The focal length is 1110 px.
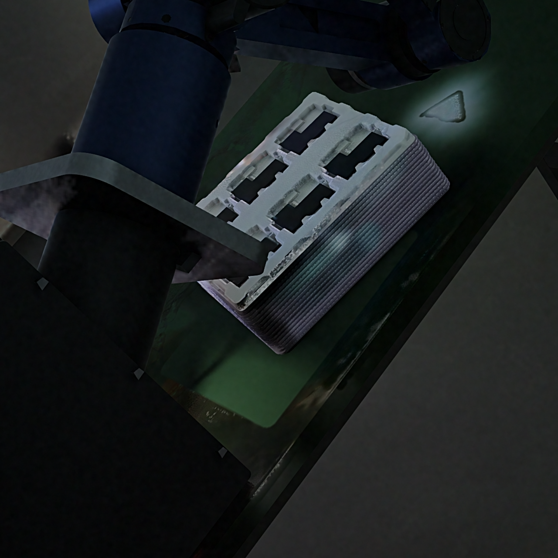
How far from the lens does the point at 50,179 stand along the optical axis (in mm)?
697

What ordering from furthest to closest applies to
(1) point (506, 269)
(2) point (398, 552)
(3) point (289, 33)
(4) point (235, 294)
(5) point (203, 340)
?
(1) point (506, 269), (2) point (398, 552), (5) point (203, 340), (4) point (235, 294), (3) point (289, 33)

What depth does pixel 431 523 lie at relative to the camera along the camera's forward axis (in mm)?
2147

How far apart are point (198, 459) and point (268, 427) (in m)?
0.662

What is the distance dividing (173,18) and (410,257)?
71.4cm

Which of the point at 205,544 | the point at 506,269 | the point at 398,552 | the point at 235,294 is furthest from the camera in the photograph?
the point at 506,269

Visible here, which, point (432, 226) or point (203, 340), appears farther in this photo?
point (203, 340)

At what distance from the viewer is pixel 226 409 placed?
144.6 cm

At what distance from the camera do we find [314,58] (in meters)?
1.001

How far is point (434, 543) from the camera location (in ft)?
6.926

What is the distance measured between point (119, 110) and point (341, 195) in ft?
2.275

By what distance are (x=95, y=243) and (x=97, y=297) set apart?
37mm

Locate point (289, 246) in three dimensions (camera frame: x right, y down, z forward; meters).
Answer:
(0.013, -0.042, 1.412)

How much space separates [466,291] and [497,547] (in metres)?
0.690

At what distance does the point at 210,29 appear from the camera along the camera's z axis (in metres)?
0.779

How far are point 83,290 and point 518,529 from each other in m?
1.491

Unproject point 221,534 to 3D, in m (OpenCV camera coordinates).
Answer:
(-0.068, 0.299, 1.293)

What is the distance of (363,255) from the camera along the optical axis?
1451mm

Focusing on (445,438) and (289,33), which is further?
(445,438)

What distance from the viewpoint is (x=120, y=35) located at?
2.563 feet

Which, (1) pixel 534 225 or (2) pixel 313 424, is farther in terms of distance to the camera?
(1) pixel 534 225

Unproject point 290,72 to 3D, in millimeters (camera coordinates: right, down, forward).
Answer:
(22, -371, 1991)

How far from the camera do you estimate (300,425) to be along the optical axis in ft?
4.392
